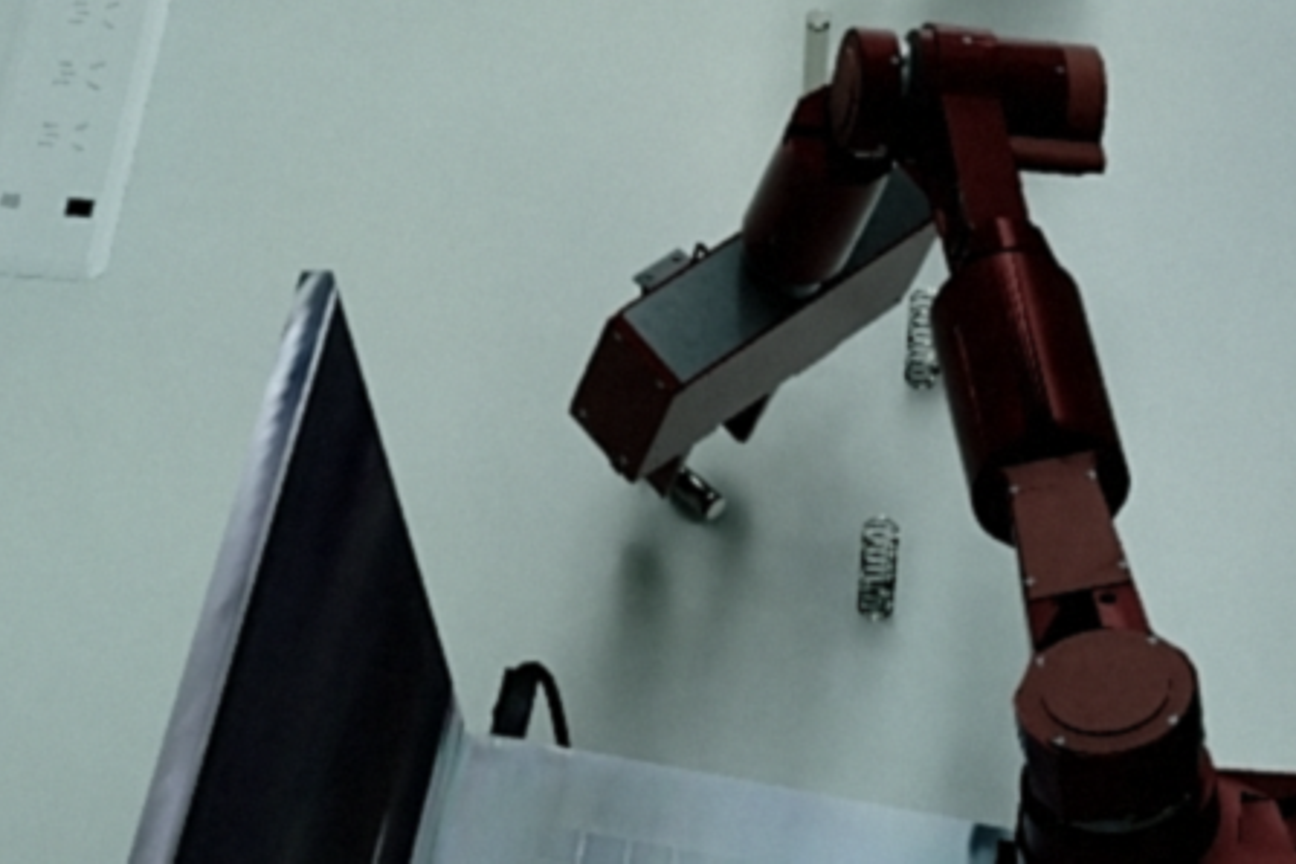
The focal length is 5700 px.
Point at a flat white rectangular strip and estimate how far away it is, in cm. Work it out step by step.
Location: (76, 39)
Edge pixels: (6, 45), (150, 81)
Size in the image = sqrt((150 - 6)^2 + (81 - 45)^2) = 148 px
True size ≈ 7.4 cm
Distance from the camera = focal length * true size / size in the image = 5700 * 7.4 / 148 = 285.0 cm
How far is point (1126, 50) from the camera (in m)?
2.758
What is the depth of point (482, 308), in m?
2.629
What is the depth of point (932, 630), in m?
2.496
